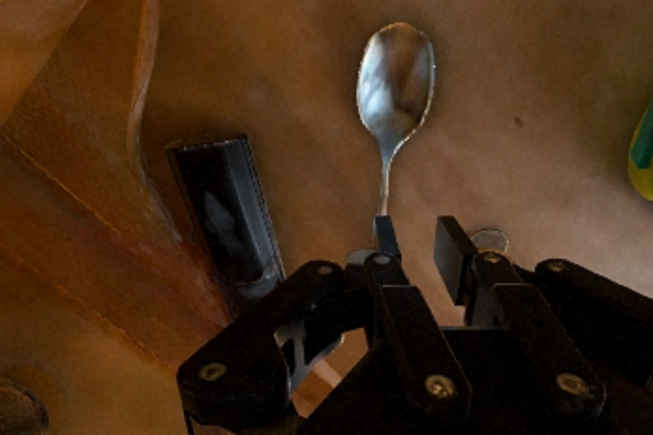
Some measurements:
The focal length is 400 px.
How far left or right, up or down, and forward or back must the fingertips move to reach the black remote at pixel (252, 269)?
(1) 0.090 metres to the right, 0.061 metres down, 0.079 metres forward (2) 0.090 metres to the left, 0.061 metres up, 0.079 metres forward (3) 0.090 metres to the right, 0.061 metres up, 0.079 metres forward (4) 0.090 metres to the left, 0.061 metres down, 0.079 metres forward
Answer: 4
Going 0.1 metres along the direction the fingers point: short of the metal spoon still?
(1) No (2) Yes
Answer: 1
Does the spot at pixel (378, 47) lie left or right of the jaws?
(1) right (2) left
Answer: 2
what move, relative to the hand itself, reaches the spot at pixel (372, 100)
(1) 0.013 metres to the left, 0.048 metres up, 0.068 metres forward (2) 0.013 metres to the left, 0.048 metres down, 0.068 metres forward
Answer: 1
